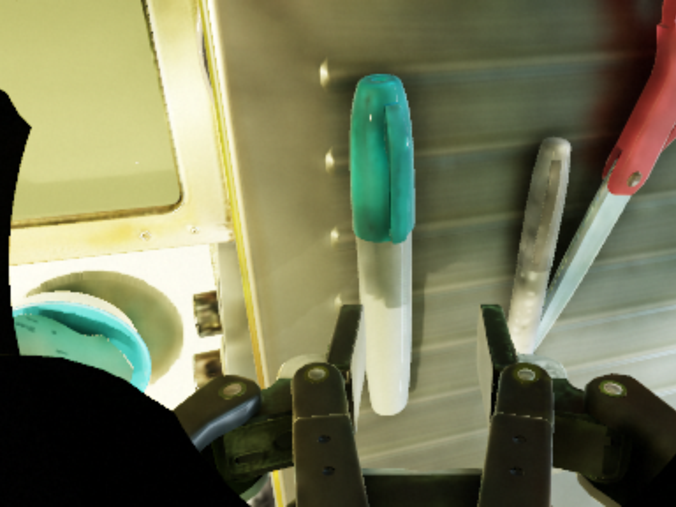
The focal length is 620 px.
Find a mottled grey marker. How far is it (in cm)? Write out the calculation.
Location: (544, 194)
Opposite edges: (521, 242), (554, 248)
Apparent span = sqrt((554 - 521)**2 + (248 - 242)**2) = 34 px
True span ~ 1.2 cm
Distance = focal length * true span / apparent span = 620 * 1.2 / 34 = 21.9 cm
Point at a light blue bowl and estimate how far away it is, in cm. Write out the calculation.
Location: (73, 308)
Opposite edges: (37, 295), (151, 362)
Apparent span = sqrt((151 - 37)**2 + (362 - 295)**2) = 132 px
True span ~ 9.0 cm
Distance = focal length * true span / apparent span = 620 * 9.0 / 132 = 42.3 cm
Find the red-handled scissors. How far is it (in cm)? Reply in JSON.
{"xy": [662, 113], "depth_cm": 21.2}
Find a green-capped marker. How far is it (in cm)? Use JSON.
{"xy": [384, 266], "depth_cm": 20.8}
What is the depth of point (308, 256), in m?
0.22
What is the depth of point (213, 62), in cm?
17.8
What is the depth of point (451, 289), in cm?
24.3
